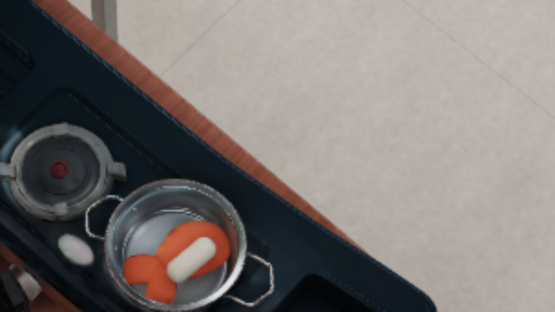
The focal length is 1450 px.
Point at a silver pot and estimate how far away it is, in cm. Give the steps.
Pixel: (159, 203)
Endpoints: (120, 288), (237, 213)
Apparent size = √((237 − 120)² + (288 − 213)²) = 139 px
Physical size ≈ 9.8 cm
Distance from the camera = focal length × physical size ÷ apparent size = 1450 × 9.8 ÷ 139 = 102.2 cm
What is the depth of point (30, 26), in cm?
111.2
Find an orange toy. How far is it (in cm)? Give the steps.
Pixel: (183, 250)
Endpoints: (143, 284), (218, 228)
Apparent size = √((218 − 143)² + (284 − 228)²) = 94 px
Physical size ≈ 6.7 cm
Distance from the camera = focal length × physical size ÷ apparent size = 1450 × 6.7 ÷ 94 = 103.4 cm
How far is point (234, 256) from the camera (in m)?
1.02
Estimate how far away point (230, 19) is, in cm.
193.9
